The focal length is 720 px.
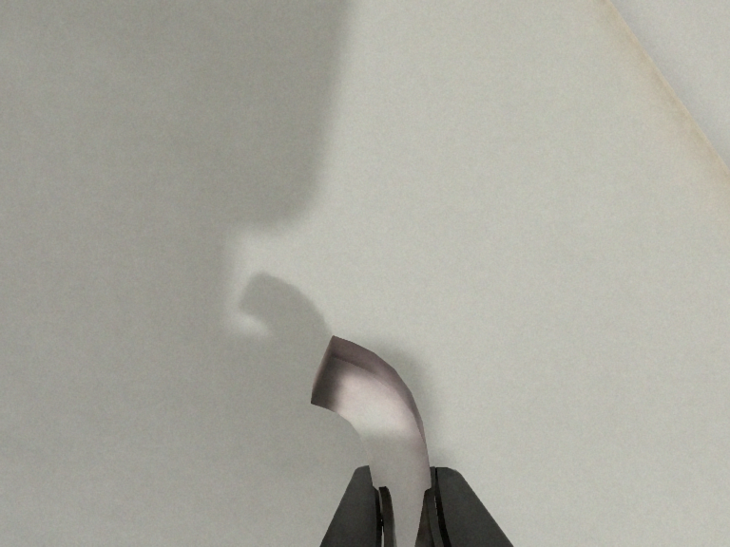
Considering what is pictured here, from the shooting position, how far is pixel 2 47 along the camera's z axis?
10.5cm

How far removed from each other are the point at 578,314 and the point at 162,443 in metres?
0.080

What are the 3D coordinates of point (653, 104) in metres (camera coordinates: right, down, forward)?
(0.036, -0.021, 0.091)

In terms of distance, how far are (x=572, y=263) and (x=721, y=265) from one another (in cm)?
2.0

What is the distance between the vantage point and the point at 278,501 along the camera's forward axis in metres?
0.136

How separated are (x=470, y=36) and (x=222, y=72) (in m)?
0.034

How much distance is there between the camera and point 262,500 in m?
0.137

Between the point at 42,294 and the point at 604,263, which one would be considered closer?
the point at 604,263

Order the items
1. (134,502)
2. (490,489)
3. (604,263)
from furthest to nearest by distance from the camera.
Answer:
(134,502) → (490,489) → (604,263)

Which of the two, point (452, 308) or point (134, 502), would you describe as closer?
point (452, 308)

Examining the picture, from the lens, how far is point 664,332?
0.343ft

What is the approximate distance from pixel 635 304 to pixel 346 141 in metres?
0.047

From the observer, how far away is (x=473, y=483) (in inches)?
4.91

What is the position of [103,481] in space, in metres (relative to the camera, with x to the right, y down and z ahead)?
(-0.052, 0.042, 0.144)

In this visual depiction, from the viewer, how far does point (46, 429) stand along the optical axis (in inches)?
5.51

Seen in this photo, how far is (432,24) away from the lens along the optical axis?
91 mm

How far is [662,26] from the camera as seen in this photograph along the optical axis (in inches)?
4.37

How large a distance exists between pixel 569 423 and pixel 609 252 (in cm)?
3.1

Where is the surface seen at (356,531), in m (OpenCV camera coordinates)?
(-0.001, 0.026, 0.073)

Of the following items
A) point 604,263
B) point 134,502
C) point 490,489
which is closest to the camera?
point 604,263

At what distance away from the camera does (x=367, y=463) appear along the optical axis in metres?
0.127

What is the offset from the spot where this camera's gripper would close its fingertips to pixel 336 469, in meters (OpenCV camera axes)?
(-0.009, 0.005, 0.037)

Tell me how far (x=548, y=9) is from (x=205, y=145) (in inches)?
2.00

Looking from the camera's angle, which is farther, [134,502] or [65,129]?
[134,502]

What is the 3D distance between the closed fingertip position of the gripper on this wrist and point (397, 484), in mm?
10

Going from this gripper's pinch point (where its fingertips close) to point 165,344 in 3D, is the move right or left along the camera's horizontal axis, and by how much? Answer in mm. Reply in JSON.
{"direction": "left", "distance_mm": 39}
